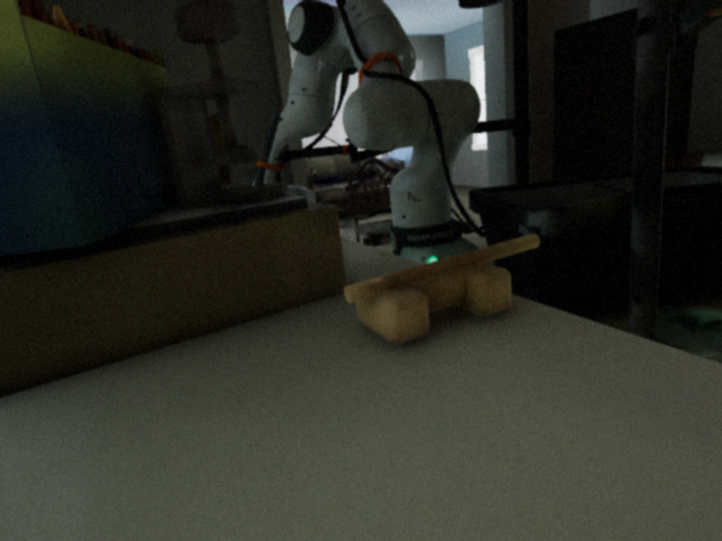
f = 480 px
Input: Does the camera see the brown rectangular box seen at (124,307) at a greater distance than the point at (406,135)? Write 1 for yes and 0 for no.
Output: 0
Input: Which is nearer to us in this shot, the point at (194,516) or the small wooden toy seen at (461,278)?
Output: the point at (194,516)
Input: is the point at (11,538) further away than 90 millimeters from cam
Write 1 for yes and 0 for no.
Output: 1
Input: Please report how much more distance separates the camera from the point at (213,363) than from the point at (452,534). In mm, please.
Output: 108 millimeters
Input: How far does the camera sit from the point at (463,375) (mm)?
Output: 190 millimeters
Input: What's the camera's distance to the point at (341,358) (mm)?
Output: 216 millimeters
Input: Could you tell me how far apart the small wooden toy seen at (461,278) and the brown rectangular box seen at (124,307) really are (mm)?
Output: 168 millimeters
